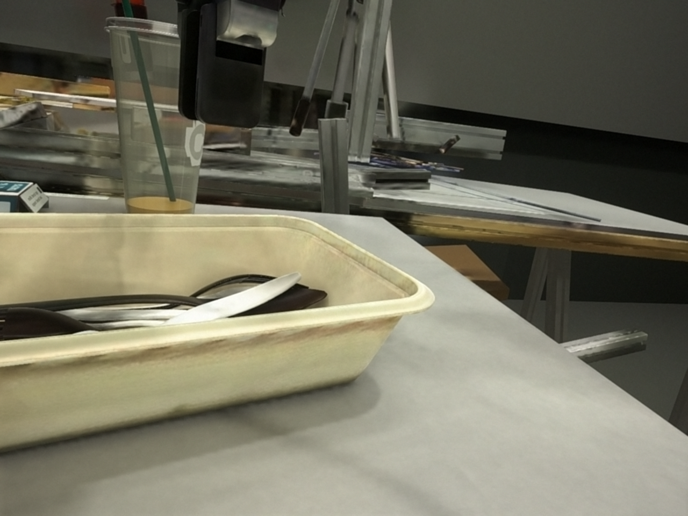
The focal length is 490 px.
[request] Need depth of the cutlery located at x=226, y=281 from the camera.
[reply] About 26.1 centimeters
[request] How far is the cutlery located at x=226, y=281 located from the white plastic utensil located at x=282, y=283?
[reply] About 3.0 centimeters
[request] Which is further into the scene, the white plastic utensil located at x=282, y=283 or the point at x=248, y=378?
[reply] The white plastic utensil located at x=282, y=283
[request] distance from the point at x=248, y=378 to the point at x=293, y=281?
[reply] About 8.2 centimeters
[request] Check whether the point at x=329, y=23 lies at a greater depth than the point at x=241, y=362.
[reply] Yes
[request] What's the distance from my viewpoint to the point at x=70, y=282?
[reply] About 25.5 centimeters
